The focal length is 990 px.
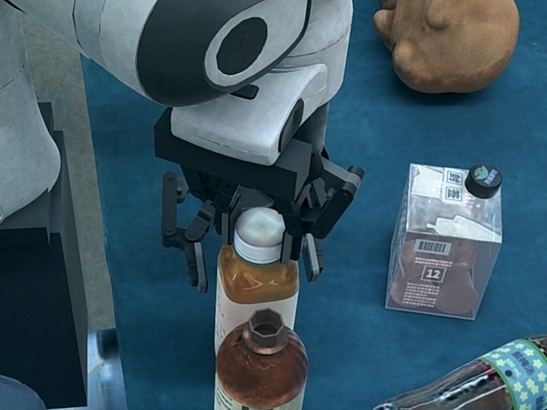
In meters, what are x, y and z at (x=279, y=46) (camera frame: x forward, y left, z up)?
(0.501, -0.003, 0.081)

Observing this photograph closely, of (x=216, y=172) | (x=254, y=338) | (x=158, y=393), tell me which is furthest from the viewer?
(x=158, y=393)

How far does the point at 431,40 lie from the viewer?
103.5cm

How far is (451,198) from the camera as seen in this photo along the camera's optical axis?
857 mm

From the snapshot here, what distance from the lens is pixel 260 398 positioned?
68.2cm

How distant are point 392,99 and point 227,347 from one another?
49.6 centimetres

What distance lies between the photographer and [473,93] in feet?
3.674

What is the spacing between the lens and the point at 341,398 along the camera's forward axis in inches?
33.44

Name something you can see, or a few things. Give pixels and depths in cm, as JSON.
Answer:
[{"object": "clear box", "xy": [432, 210], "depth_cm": 84.7}]

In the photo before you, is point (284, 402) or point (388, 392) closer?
point (284, 402)

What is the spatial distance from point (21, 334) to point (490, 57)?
58.3 centimetres

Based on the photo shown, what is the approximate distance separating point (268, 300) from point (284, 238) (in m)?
0.067

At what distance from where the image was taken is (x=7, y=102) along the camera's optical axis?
0.861 m

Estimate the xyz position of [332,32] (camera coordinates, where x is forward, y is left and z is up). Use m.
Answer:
(0.559, -0.033, 0.098)

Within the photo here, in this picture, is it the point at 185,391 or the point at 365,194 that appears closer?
the point at 185,391

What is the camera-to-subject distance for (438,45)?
3.390 ft

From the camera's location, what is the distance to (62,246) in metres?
0.973

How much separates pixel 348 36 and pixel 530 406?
0.383m
